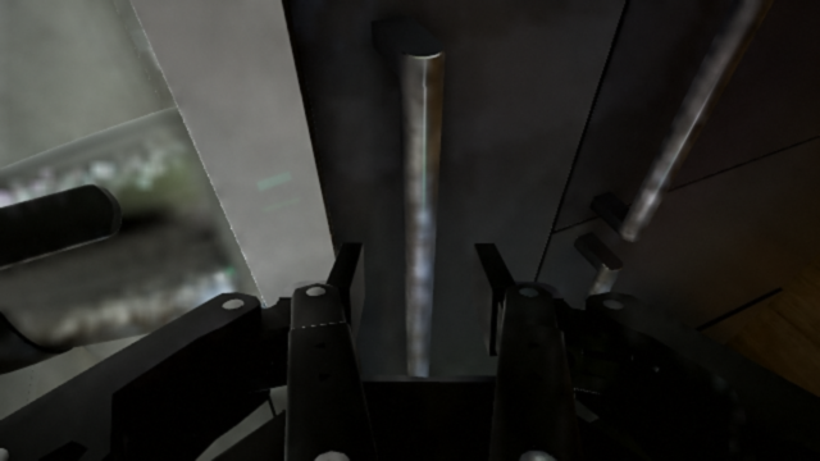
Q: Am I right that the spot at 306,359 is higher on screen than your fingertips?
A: No.
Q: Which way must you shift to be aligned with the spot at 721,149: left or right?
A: right
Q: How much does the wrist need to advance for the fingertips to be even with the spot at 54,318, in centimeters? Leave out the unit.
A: 8.3
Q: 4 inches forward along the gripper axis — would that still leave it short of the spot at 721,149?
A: Yes.
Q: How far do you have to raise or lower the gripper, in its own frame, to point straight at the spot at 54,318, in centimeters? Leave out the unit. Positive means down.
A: 6.8
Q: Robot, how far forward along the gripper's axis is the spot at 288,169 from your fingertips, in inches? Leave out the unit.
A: 0.6
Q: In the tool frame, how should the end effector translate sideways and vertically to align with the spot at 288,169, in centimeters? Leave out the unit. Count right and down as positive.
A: (-4.7, -3.2)
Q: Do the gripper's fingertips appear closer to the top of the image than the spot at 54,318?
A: Yes.
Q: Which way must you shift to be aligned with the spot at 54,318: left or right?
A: left
